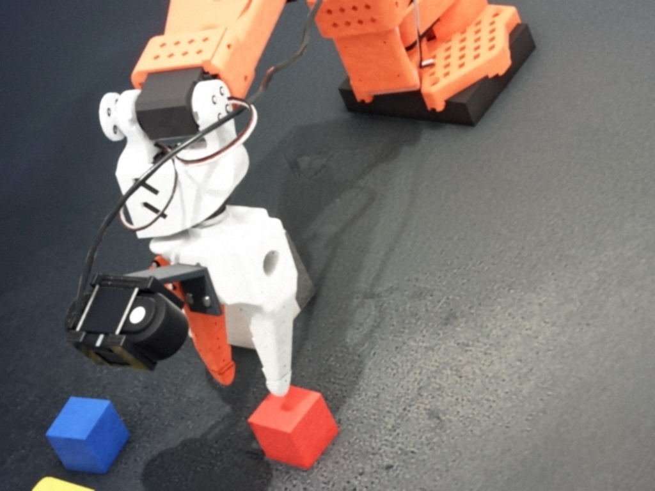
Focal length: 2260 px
**What's the depth of the blue cube at <89, 447> in this frame? No need to be exact. Reply in plain English.**
4 ft from the camera.

**Is the point at <538, 372> at less than 2 ft from the camera?**
No.

**Quick one: depth of the red cube at <288, 418>? No need to be exact. Reply in plain English.**
Depth: 4 ft.

**For this image, determine the depth of the point at <587, 243>. No need to be exact. Reply in plain English.**
I'd say 4 ft.

**How far does the point at <139, 335> lie from the point of view of this shot? No need to be exact. Reply in plain English.**
4 ft from the camera.

**The point at <80, 142> — depth? No need to be exact. Reply in plain English.**
5 ft, roughly.

**I'd like the distance from the camera to the point at <73, 172>. No need to be exact. Reply in plain English.**
Estimated at 5 ft.

